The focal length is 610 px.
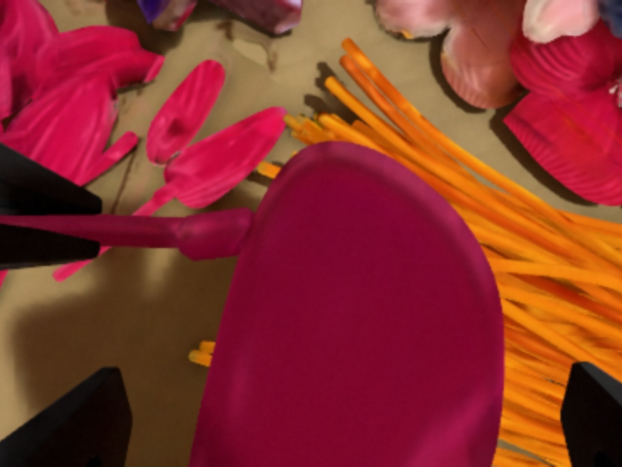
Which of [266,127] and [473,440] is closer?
[473,440]

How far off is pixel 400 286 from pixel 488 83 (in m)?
0.225

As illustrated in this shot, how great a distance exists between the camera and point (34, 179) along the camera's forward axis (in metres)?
0.117

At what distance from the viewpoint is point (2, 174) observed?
0.111 meters

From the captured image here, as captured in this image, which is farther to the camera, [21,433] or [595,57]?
[595,57]

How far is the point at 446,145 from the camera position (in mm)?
284

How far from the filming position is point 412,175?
132 millimetres

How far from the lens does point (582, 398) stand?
4.00 inches

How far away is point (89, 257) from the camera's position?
13.1 centimetres

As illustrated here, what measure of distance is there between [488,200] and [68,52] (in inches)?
8.53

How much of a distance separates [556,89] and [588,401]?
0.747 ft

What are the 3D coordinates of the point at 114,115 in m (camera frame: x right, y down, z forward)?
(-0.097, -0.058, 0.306)

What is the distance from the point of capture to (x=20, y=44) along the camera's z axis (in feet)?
0.992

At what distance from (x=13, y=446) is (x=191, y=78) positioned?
27.3 centimetres

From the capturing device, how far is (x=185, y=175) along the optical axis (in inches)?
12.81

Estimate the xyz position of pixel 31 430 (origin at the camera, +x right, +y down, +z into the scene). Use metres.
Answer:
(-0.038, 0.027, 0.086)

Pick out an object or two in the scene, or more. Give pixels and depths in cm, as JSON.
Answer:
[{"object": "pink petal", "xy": [208, 156], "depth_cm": 32.6}, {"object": "orange pipe cleaners", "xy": [329, 81], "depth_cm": 28.9}]

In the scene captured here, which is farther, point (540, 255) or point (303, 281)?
point (540, 255)
